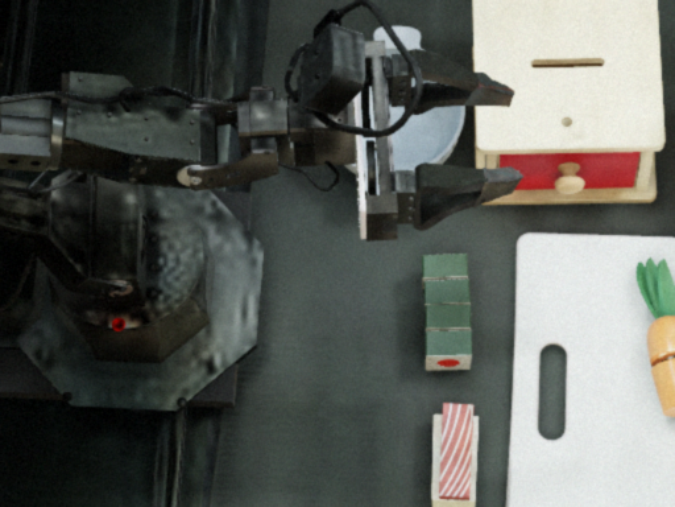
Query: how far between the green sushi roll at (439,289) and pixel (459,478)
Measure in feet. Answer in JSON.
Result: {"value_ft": 0.5}
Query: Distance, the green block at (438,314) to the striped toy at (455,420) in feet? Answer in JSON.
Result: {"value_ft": 0.3}
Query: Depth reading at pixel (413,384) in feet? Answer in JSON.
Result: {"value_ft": 5.9}
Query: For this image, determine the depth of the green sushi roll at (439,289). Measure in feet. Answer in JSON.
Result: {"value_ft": 5.9}
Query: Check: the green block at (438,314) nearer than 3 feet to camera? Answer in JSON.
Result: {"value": false}
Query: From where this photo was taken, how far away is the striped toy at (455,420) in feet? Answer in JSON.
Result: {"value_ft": 5.8}
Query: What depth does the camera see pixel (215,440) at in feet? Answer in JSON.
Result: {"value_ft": 5.9}
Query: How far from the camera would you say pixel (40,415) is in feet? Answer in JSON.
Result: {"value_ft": 6.0}
